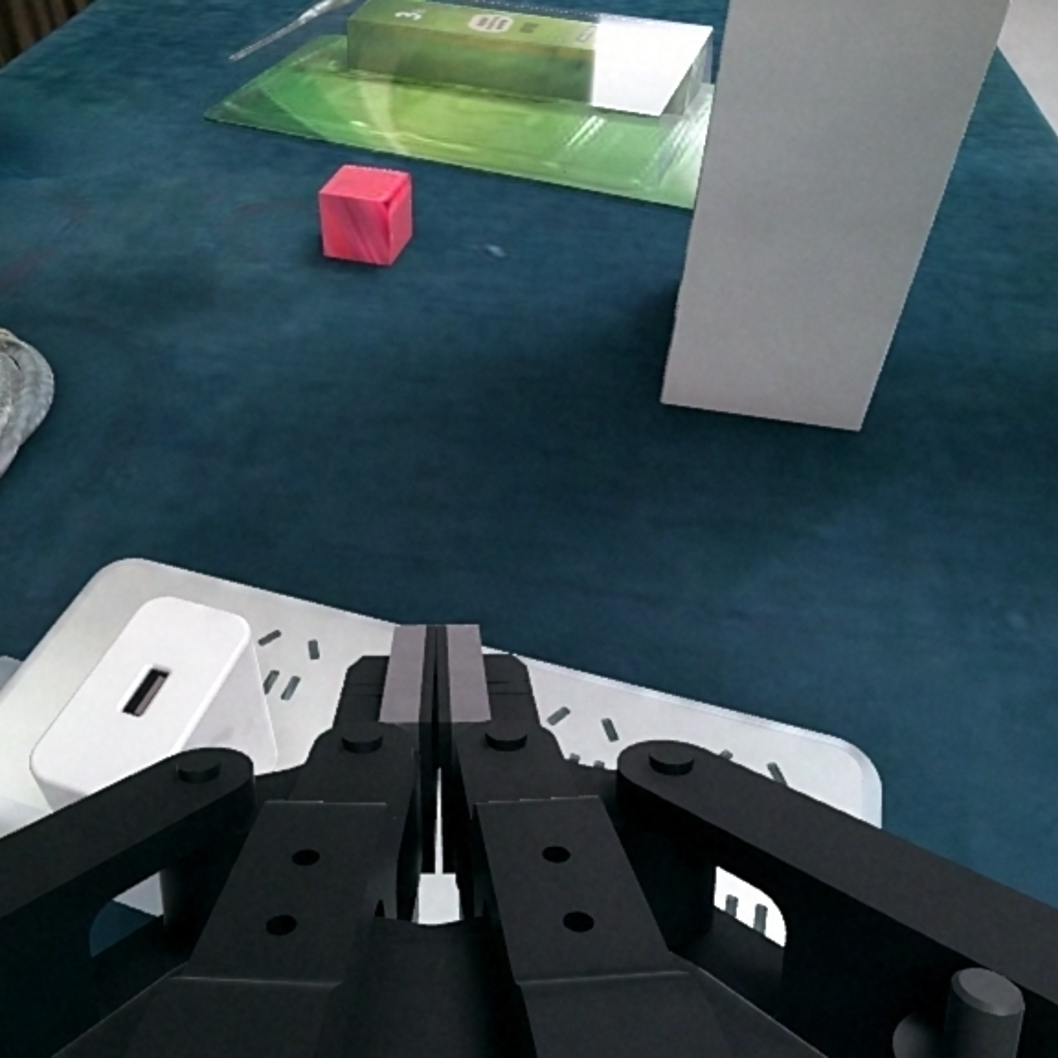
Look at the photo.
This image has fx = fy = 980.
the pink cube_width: 48 mm
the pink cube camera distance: 476 mm
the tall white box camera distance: 360 mm
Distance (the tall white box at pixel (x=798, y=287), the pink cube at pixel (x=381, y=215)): 207 mm
